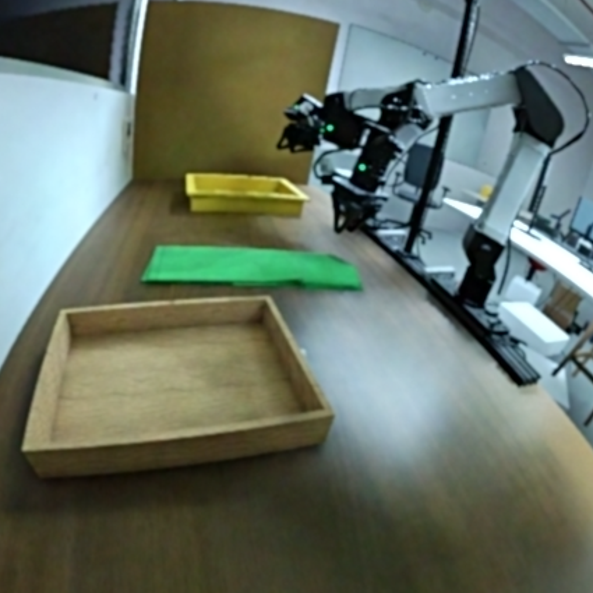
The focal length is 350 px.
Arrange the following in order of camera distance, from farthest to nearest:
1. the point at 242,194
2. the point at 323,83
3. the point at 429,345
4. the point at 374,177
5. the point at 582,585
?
the point at 323,83, the point at 242,194, the point at 374,177, the point at 429,345, the point at 582,585

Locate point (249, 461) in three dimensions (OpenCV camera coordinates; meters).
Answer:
(-0.044, 0.151, 0.294)

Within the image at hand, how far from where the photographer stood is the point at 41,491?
212 mm

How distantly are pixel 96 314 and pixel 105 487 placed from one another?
22.9 cm

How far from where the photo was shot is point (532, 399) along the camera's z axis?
17.64 inches

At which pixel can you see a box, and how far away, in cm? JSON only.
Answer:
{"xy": [182, 364], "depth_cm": 38.7}

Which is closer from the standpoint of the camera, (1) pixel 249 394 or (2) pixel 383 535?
(2) pixel 383 535

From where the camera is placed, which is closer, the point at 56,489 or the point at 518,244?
the point at 56,489

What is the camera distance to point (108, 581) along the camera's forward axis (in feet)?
0.55

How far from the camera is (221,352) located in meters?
0.42

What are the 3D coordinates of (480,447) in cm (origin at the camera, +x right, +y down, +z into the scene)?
(22.4, 17.2, 35.0)

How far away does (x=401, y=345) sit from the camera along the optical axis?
1.680 ft

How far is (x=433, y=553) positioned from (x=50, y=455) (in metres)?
0.34

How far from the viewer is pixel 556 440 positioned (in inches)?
14.73

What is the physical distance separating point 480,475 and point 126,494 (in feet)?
1.19

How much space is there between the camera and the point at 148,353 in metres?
0.39

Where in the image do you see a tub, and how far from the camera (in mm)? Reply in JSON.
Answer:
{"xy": [285, 200], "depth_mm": 1005}

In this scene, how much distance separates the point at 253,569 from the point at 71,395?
10.21 inches

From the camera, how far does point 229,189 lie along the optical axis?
1189mm
